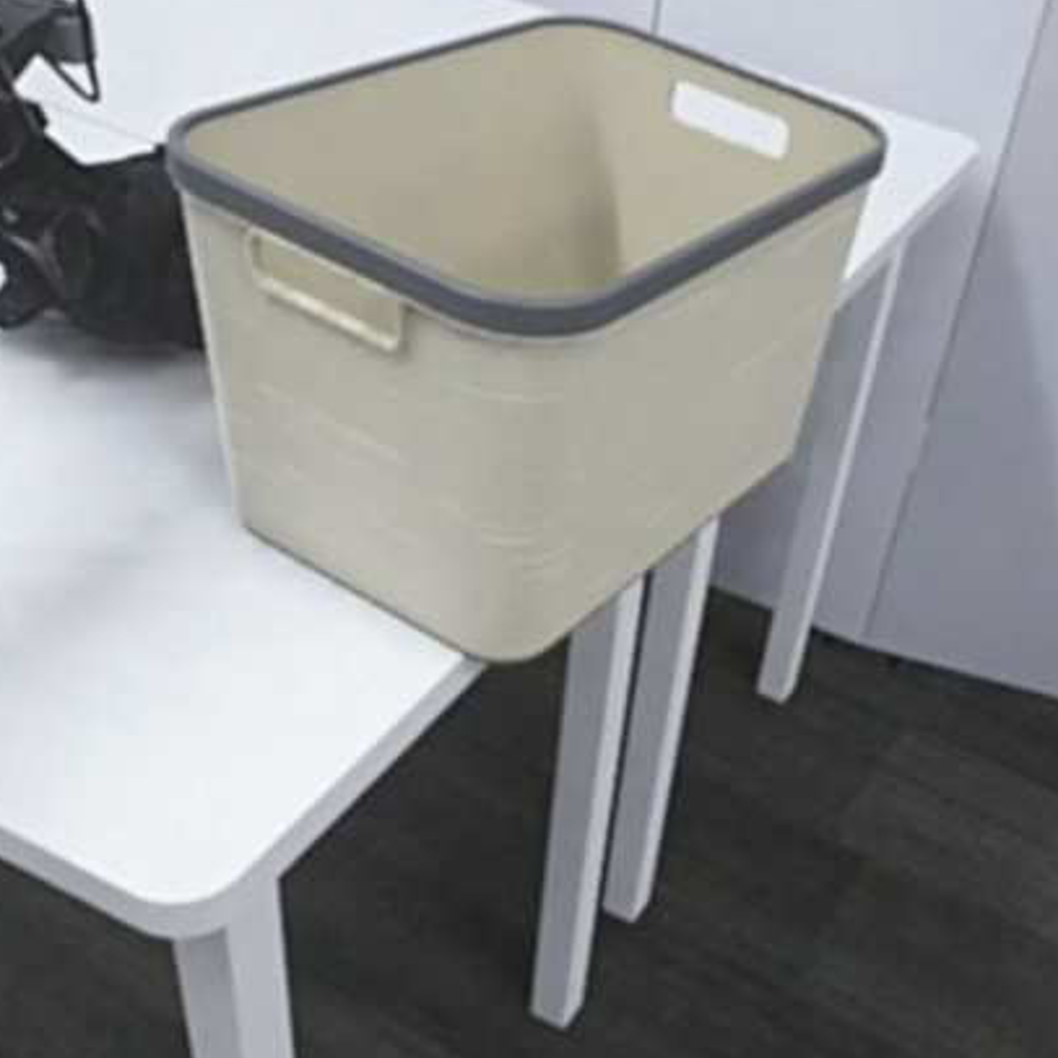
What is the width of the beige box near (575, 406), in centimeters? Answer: Best guess: 35.6cm.
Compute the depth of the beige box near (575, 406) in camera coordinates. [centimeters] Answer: Depth: 62.9cm.
